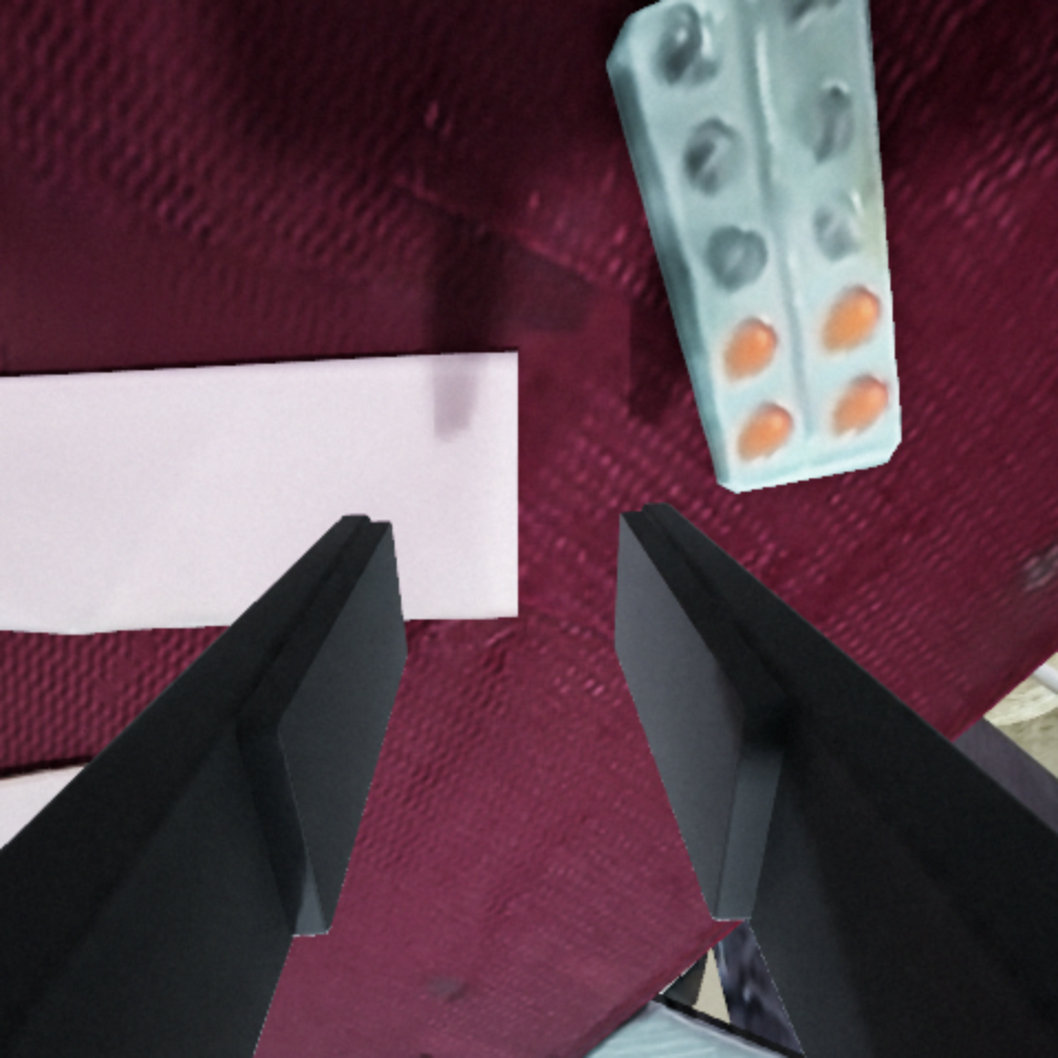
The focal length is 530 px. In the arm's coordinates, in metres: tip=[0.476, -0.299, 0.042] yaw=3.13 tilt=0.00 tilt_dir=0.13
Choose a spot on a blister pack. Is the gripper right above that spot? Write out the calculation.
Blister pack: at (743, 91)
Spot straight below the gripper: (506, 502)
Gap right in the image ~ 0.042 m
Gap up in the image ~ 0.070 m
Image right, in the arm's axes = (cos(yaw), sin(yaw)) = (cos(3.13), sin(3.13)) = (-1.000, 0.012)
Image up, in the arm's axes = (-sin(yaw), cos(yaw)) = (-0.012, -1.000)
Move = gap right * image right + gap up * image up = 0.042 * (-1.000, 0.012) + 0.070 * (-0.012, -1.000) = (-0.043, -0.069) m
New position = tip + move = (0.476, -0.299) + (-0.043, -0.069) = (0.433, -0.368) m
Distance to move = sqrt((-0.043)**2 + (-0.069)**2) = 0.081 m
Lined up (within 0.02 m)? 0.081 >= 0.02, so no
